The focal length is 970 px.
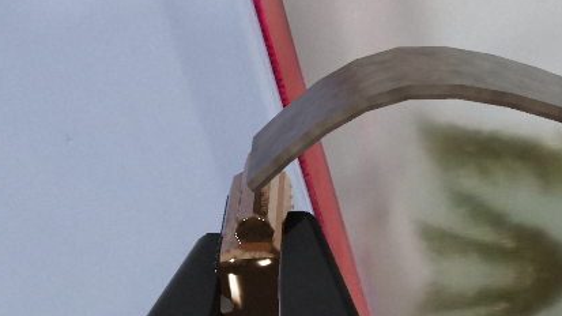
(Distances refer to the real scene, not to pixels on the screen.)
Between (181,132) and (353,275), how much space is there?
0.045 meters

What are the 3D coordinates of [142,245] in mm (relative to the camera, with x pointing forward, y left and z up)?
(205, 29, -18)

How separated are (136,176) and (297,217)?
0.334ft

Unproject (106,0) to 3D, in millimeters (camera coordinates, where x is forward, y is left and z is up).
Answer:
(181, 33, 29)

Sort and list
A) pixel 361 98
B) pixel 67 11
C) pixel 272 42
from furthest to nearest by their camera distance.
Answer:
pixel 67 11 → pixel 272 42 → pixel 361 98

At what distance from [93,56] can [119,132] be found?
17 mm

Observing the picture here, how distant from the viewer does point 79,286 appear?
210mm

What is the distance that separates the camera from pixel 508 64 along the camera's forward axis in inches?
3.85

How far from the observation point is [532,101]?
0.293ft

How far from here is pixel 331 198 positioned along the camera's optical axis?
0.623 feet

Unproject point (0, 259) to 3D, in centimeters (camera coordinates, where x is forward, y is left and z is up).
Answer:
(20.7, 5.9, -2.1)

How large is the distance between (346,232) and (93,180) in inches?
2.09

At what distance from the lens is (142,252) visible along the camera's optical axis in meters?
0.206

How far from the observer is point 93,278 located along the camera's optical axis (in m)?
0.209

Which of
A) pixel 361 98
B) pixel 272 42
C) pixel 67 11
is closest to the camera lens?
pixel 361 98

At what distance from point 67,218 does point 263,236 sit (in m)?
0.117

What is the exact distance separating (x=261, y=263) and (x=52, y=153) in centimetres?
11.3

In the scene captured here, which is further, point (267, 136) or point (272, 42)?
point (272, 42)

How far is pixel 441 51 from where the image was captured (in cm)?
9.8

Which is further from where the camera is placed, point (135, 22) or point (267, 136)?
point (135, 22)

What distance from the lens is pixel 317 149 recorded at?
0.609 ft

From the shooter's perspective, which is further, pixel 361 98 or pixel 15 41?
pixel 15 41

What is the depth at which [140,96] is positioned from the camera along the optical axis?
190mm
